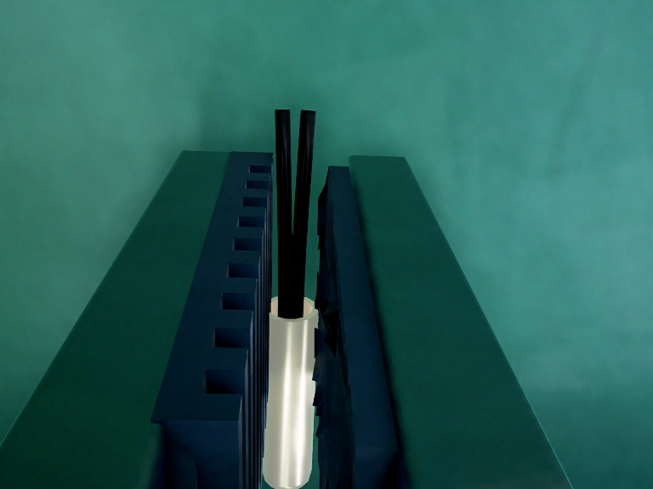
Can you measure the surface at [123, 314] to the surface at [83, 379] (cm)?
0.6 centimetres
The surface at [173, 183] to the surface at [454, 342], how far (cm)?
3.1 centimetres
Could you work out the distance between the surface at [354, 165] and the surface at [309, 409] (cm)?
2.7 centimetres
How far does the camera sit from the surface at [83, 379] (cm)?
3.5 centimetres
